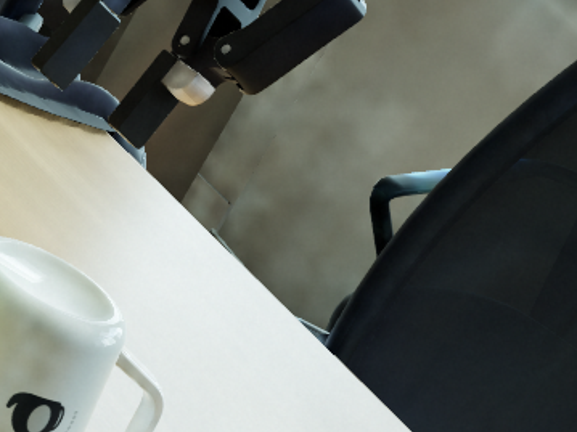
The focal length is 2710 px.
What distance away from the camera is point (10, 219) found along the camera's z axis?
1442 mm

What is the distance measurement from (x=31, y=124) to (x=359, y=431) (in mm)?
310

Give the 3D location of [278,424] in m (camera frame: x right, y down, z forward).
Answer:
(-0.005, 0.106, 1.380)

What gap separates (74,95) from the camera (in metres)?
1.68

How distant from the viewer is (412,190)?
8.956ft

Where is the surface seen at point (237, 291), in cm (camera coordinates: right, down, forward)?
(-2.9, 4.3, 153.8)

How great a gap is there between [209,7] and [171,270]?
460mm

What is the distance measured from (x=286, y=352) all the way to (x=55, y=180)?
171 mm

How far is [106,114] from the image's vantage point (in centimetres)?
169.5

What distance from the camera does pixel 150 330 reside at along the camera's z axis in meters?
1.40

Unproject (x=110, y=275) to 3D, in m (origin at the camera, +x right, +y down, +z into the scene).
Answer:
(-0.095, 0.032, 1.446)

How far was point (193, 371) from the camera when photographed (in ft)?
4.54

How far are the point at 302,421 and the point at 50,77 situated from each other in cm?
36.2

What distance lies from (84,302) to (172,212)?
1.625 feet

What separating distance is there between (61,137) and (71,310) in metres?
0.54

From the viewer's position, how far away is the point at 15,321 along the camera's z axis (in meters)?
1.07

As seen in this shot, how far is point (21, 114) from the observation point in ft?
5.32

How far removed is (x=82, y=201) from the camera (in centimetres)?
153.4
